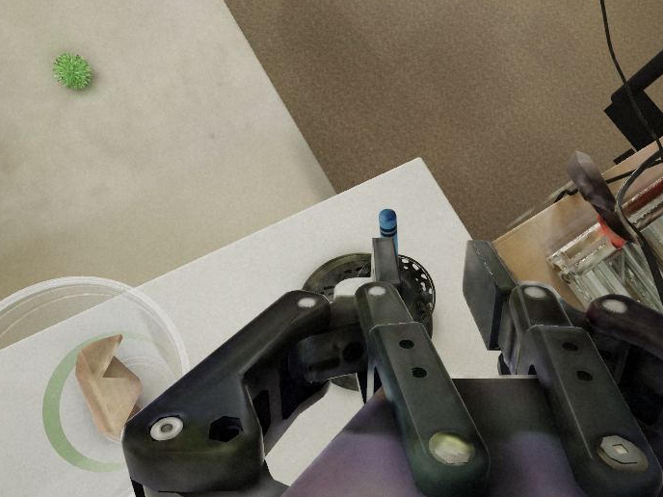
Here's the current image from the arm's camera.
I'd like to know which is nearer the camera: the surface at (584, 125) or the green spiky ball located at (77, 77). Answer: The green spiky ball located at (77, 77) is closer.
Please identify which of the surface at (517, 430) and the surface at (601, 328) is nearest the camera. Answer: The nearer one is the surface at (517, 430).
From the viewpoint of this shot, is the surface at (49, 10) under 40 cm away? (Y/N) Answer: N
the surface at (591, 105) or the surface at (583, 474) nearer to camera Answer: The nearer one is the surface at (583, 474).
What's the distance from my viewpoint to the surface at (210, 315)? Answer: Roughly 31.3 cm from the viewpoint.
